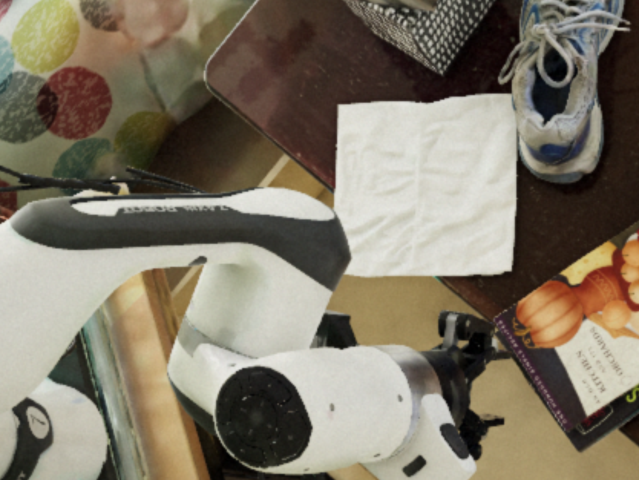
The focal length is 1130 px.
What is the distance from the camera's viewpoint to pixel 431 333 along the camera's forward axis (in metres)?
1.515

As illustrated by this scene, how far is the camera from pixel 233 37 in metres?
1.397

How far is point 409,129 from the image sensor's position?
127.7 cm

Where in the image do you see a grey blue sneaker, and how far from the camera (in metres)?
(566,60), 1.126 metres

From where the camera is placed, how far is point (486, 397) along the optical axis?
4.811ft

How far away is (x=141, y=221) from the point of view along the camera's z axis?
726 millimetres

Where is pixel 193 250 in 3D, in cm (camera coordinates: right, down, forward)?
(-8.2, 0.7, 75.2)

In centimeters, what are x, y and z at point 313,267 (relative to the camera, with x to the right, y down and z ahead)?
(-0.4, 2.0, 80.5)

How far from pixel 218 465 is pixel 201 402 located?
0.536m

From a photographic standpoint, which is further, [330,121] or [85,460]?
[330,121]

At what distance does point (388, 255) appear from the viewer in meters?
1.248

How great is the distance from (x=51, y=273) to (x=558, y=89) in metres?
0.686

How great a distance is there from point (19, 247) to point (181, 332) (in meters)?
0.187

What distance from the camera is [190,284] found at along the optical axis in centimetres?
152.7

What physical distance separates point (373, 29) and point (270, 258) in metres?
0.584

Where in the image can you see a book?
(630, 290)

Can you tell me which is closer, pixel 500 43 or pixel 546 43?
pixel 546 43

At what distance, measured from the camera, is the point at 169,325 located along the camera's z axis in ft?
4.489

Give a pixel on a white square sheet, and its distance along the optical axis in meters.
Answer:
(437, 212), 1.241 meters

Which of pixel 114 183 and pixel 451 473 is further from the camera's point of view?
pixel 114 183
